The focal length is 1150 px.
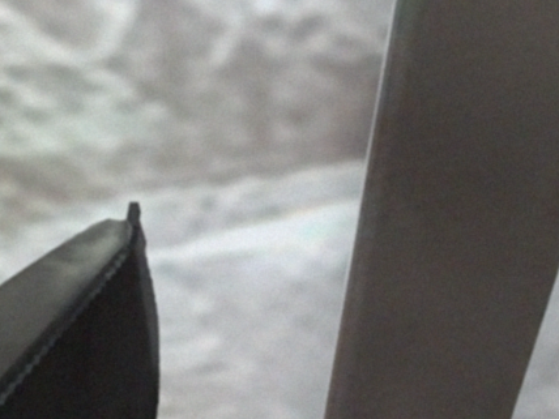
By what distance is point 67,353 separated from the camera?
7.3 cm

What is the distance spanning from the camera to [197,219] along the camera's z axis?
5.42 inches

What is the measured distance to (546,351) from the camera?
0.147 metres

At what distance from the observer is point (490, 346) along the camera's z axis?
5.37 inches

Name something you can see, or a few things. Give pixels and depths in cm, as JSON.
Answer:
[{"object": "long flat file", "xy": [431, 336], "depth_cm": 13.6}]

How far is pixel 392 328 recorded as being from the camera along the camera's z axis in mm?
136

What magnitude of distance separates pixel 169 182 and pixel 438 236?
3.2 cm

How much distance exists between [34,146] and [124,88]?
0.044ft

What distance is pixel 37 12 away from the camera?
125 mm

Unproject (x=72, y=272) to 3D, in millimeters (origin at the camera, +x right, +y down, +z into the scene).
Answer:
(-14, 4, 81)

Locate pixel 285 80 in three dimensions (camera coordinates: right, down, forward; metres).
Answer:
(0.001, -0.014, 0.128)

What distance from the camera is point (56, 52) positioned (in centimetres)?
12.7

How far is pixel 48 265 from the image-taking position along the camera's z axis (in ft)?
0.271
